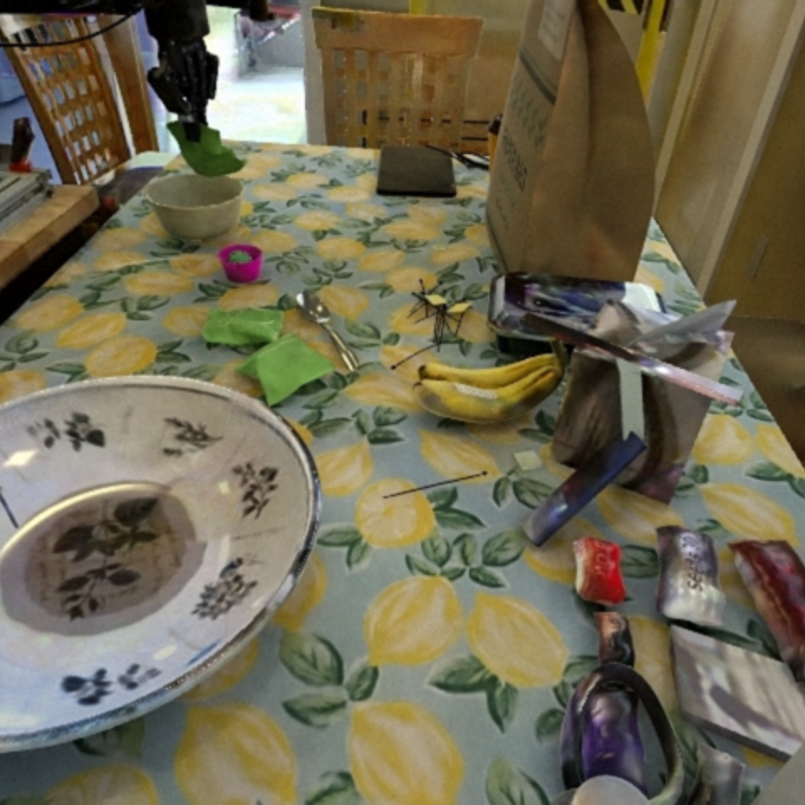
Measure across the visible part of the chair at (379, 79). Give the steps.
Physical size ≈ 37.2 cm
Opposite edges: (322, 76), (467, 85)
Size in the image = √((467 - 322)² + (85 - 76)²) = 145 px
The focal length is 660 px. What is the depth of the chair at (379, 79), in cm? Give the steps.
Distance from the camera = focal length × physical size / size in the image = 660 × 37.2 / 145 = 169.3 cm
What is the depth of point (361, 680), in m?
0.463
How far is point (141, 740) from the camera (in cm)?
42.4
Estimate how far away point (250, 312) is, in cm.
81.4
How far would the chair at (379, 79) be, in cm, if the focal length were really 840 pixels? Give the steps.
Distance from the camera = focal length × physical size / size in the image = 840 × 37.2 / 145 = 215.5 cm
